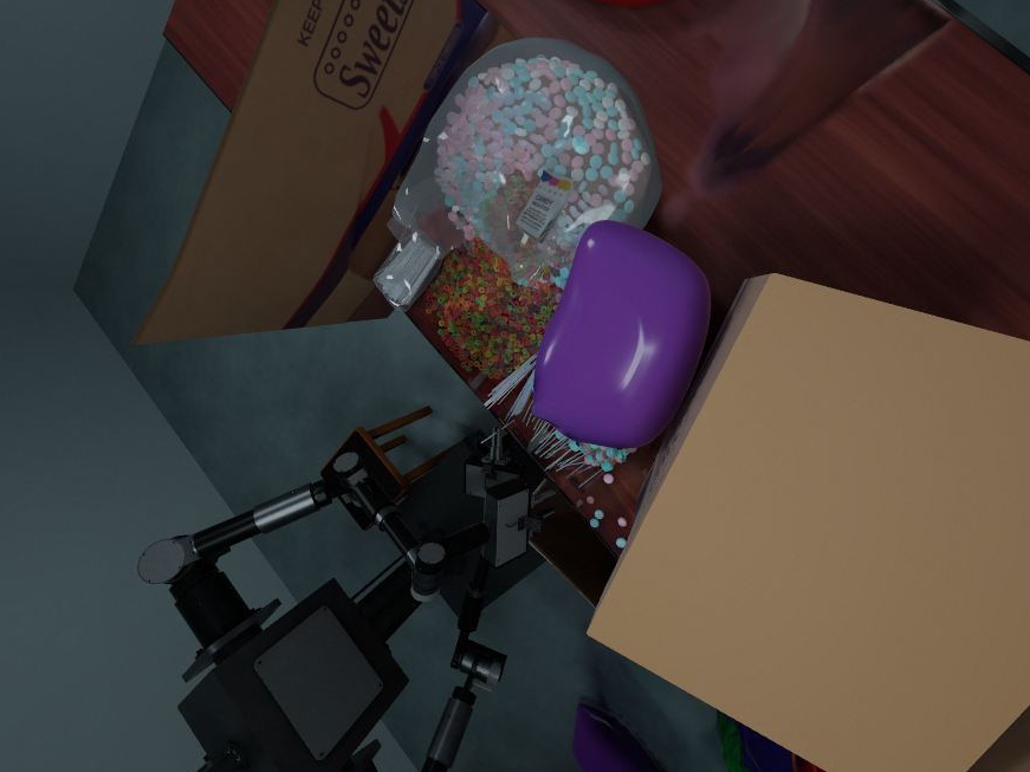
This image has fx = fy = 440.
To pick up the purple container at (653, 325), how wide is it across? Give it in cm. Round it. Spell it out.
twenty-four centimetres
Looking at this picture, how long is the purple container at (653, 325)? Give it in cm. Round it. Spell it out.
thirty-five centimetres
How distant is the clear plastic bag at (616, 119) from the cardboard box at (844, 529)? Give it in cm. Round it. Spell it out.
seventy-two centimetres
What's the z-distance of the cardboard box at (844, 529) from the camera? Give it in cm. Round it. Spell it out.
forty-five centimetres
